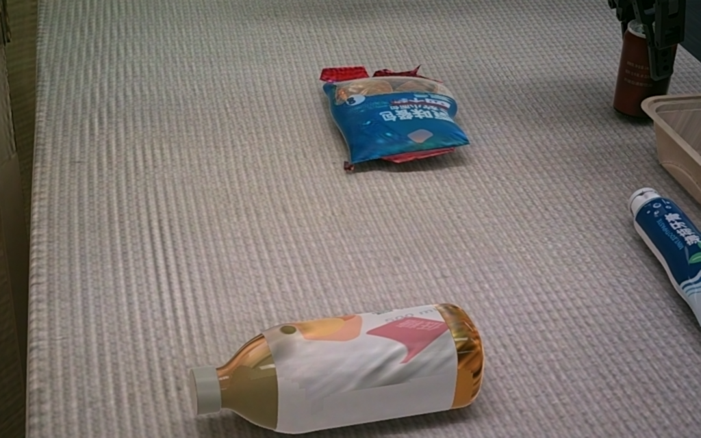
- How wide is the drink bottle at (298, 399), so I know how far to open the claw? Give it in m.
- 0.069 metres
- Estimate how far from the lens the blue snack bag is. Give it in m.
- 1.084 metres
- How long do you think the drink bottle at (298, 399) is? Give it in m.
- 0.169 metres
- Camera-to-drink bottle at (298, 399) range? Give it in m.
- 0.726 metres
